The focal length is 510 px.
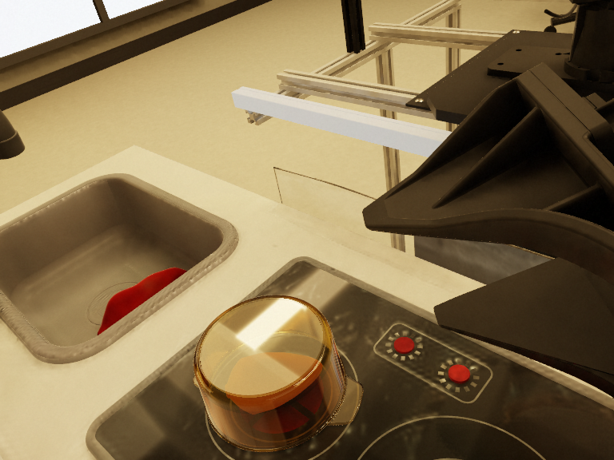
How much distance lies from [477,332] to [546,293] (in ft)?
0.117

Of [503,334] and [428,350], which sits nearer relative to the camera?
[503,334]

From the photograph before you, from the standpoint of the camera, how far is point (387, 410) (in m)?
0.279

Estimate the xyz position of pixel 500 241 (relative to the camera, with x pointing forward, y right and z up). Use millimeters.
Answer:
(165, 63, -4)

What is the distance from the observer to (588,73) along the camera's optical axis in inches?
17.62

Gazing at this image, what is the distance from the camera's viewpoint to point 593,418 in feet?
0.842

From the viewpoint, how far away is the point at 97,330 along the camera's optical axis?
0.474 metres

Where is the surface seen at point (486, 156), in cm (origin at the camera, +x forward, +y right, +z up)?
(17.7, 6.2, 2.5)

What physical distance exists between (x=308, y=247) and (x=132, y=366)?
157 millimetres

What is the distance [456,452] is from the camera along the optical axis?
25.4 cm

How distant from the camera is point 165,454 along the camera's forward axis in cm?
27.9

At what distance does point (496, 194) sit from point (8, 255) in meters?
0.503

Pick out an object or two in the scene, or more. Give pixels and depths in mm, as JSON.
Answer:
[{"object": "amber clear pot", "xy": [249, 366], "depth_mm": 269}]

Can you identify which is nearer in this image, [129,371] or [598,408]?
[598,408]

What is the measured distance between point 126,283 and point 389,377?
0.328m

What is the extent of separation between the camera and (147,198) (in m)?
0.529

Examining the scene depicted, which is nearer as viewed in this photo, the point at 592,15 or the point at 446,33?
the point at 592,15

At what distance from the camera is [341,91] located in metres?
0.601
